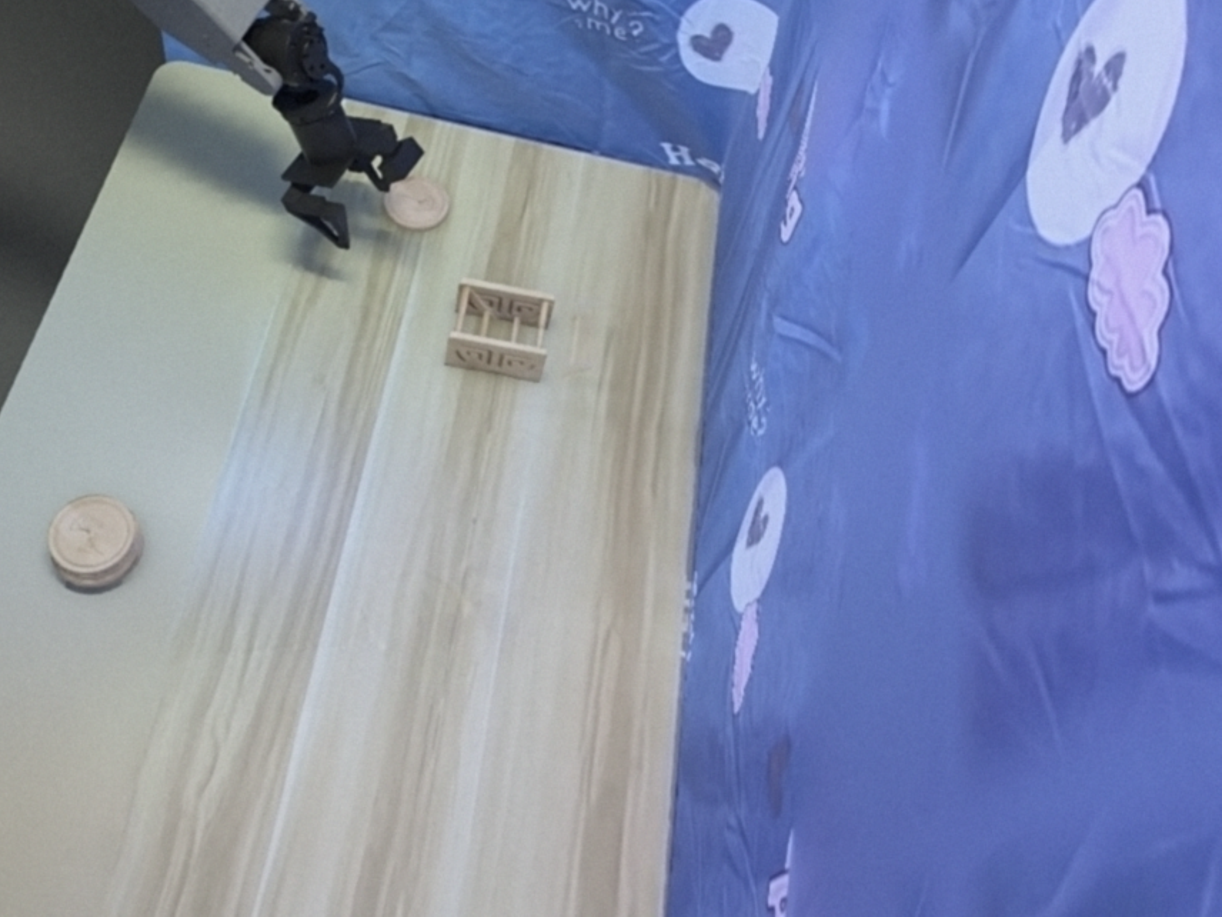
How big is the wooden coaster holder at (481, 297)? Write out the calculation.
True span ≈ 9.7 cm
Edge pixels: (455, 321), (543, 338)
Span in pixels = √((543 − 455)² + (338 − 321)²) = 90 px
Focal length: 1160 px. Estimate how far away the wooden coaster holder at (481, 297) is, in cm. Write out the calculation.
Depth = focal length × true span ÷ span in pixels = 1160 × 9.7 ÷ 90 = 125.0 cm
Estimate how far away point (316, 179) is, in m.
1.18
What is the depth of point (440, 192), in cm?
140.2
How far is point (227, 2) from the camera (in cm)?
105.3
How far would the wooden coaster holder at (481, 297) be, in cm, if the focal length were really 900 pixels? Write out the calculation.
Depth = focal length × true span ÷ span in pixels = 900 × 9.7 ÷ 90 = 97.0 cm
